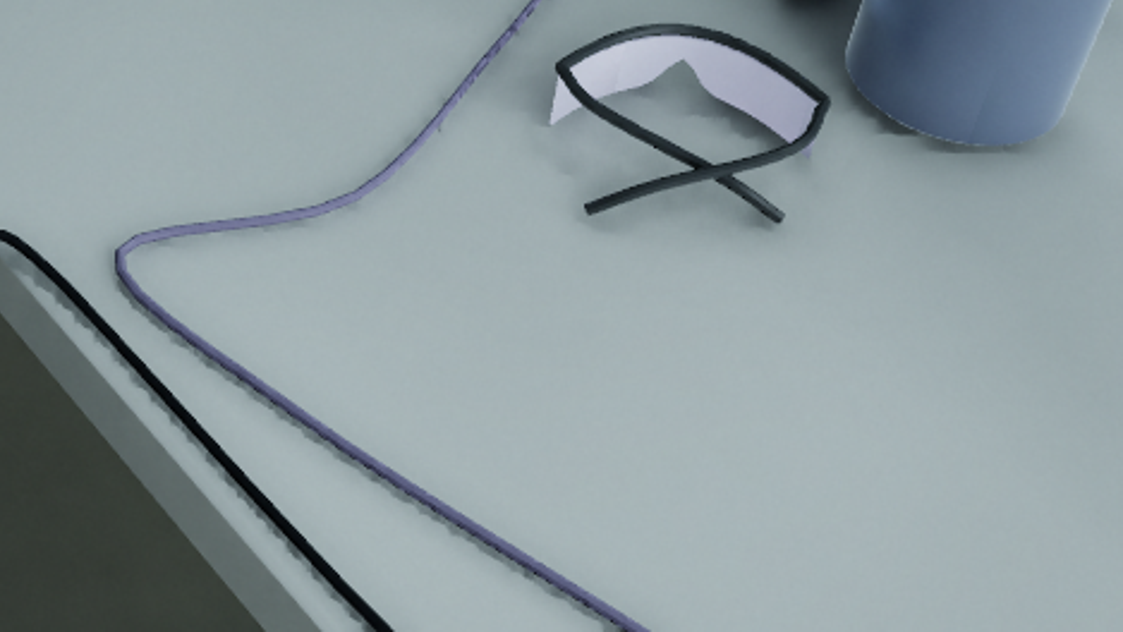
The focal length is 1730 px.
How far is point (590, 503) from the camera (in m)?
0.442
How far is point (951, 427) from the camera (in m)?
0.474
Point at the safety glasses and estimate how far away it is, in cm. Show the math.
Position in the image: (781, 87)
Opposite edges: (551, 115), (820, 128)
Apparent span = √((820 - 551)² + (128 - 115)²) = 269 px
Real span ≈ 8.5 cm
Distance from the camera = focal length · real span / apparent span = 1730 · 8.5 / 269 = 54.7 cm
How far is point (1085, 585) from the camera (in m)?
0.435
